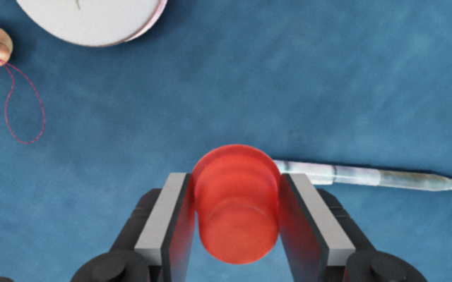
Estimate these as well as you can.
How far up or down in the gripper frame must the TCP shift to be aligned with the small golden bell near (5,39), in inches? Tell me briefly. Approximately 2.1 inches up.
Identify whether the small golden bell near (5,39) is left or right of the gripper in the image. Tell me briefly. From what I can see, left.
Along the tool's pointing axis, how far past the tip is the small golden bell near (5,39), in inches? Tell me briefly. Close to 2.9 inches.
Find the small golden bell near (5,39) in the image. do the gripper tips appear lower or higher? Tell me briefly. The gripper tips are lower in the image.
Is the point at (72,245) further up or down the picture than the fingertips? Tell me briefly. The point at (72,245) is further down in the picture.
